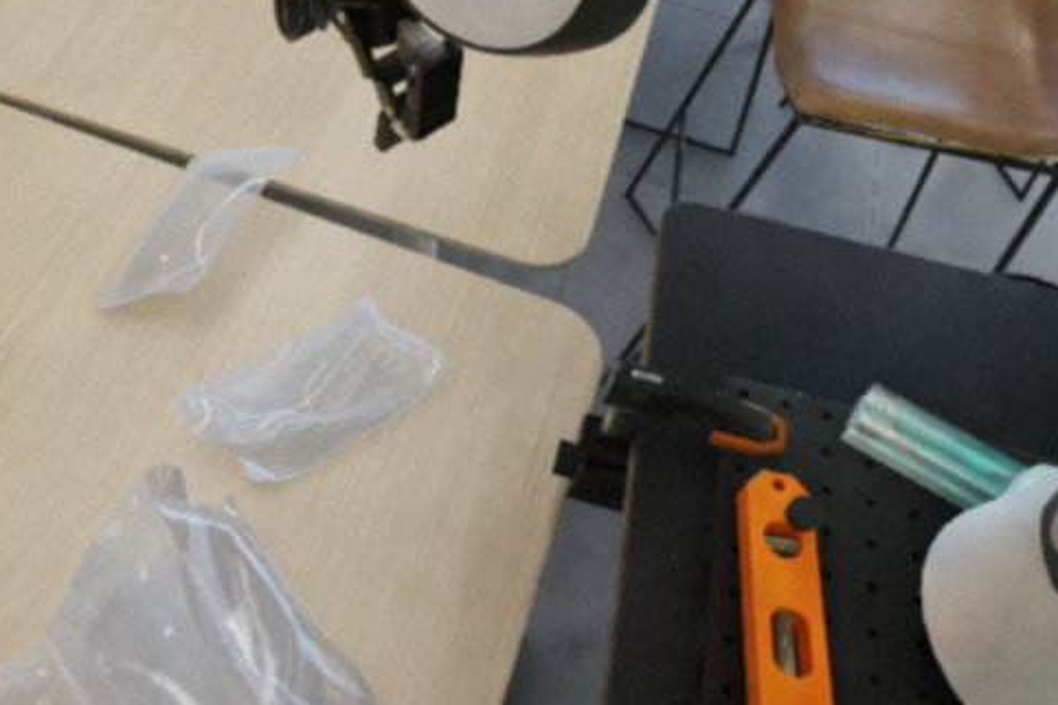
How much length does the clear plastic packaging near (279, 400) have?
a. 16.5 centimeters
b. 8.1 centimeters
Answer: a
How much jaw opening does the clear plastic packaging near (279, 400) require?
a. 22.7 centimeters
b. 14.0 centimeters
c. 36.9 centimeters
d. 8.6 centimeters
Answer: d
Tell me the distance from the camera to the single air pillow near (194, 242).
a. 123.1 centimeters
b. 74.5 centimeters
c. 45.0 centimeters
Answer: b
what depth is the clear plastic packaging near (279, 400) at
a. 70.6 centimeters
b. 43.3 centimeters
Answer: a
